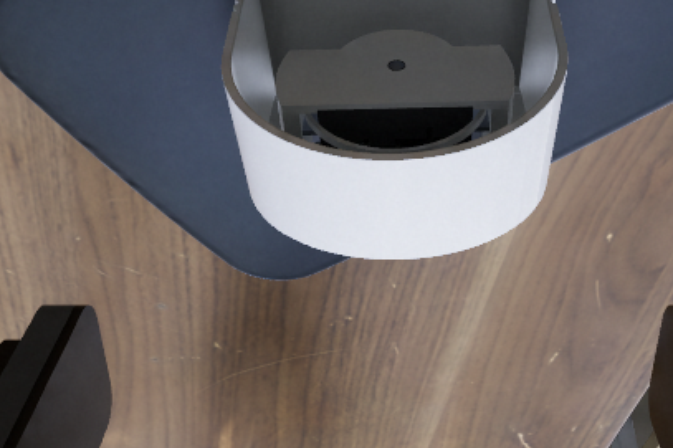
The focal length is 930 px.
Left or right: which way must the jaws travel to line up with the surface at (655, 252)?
right
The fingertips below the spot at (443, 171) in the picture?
yes
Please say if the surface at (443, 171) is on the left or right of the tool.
right
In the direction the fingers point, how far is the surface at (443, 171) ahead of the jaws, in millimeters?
53 mm
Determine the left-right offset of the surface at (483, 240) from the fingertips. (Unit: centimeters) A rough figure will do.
2 cm to the right
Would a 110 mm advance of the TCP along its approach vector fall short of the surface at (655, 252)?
yes
